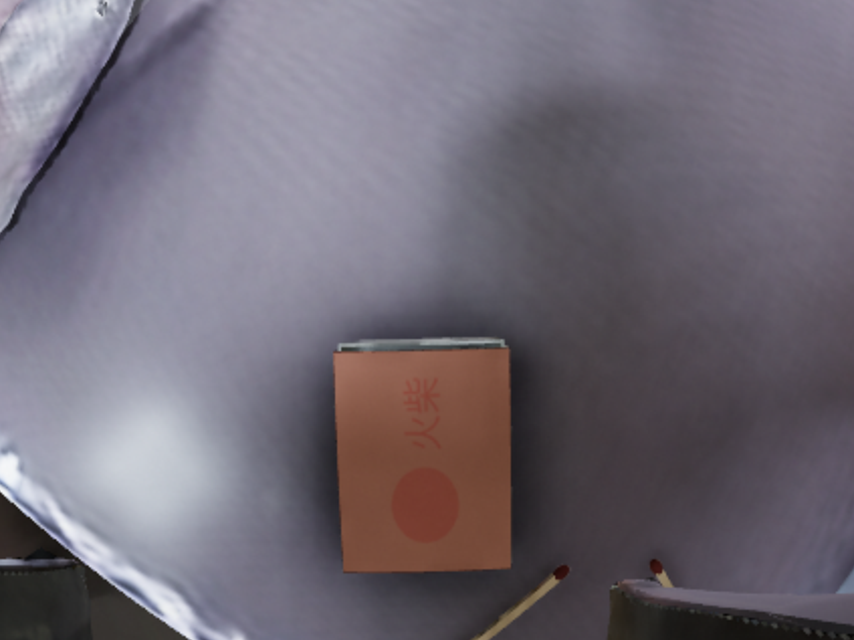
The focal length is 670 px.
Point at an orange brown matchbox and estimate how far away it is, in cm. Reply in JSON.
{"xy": [400, 489], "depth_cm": 12.9}
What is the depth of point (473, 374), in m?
0.131
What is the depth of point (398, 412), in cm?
13.0
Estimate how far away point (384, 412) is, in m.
0.130
